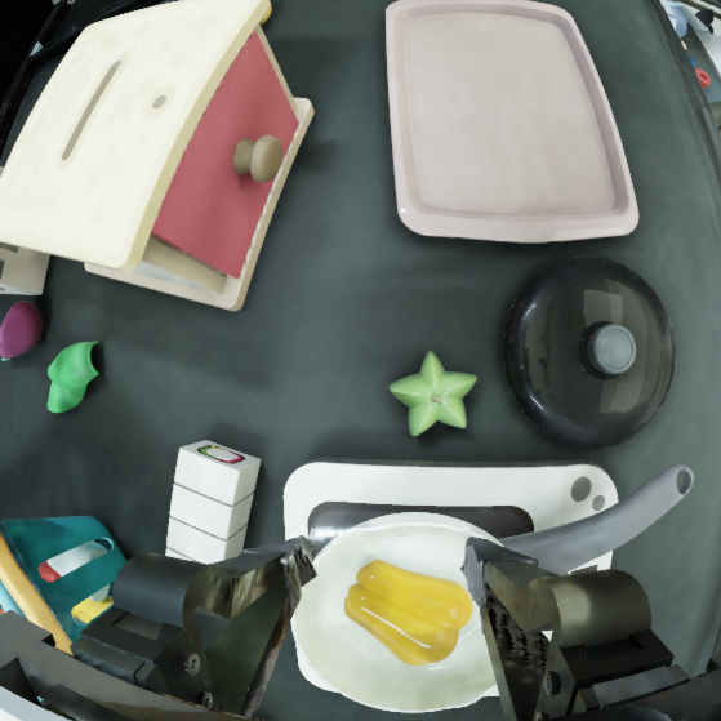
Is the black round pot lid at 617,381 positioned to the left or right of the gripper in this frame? right
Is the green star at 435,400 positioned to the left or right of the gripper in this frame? right
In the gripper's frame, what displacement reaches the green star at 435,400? 0.7 inches to the right, 2.1 inches up, 2.2 inches forward
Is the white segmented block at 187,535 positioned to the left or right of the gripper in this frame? left
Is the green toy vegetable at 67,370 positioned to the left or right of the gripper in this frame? left
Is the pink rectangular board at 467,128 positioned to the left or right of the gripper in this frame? right
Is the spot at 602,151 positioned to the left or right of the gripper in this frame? right
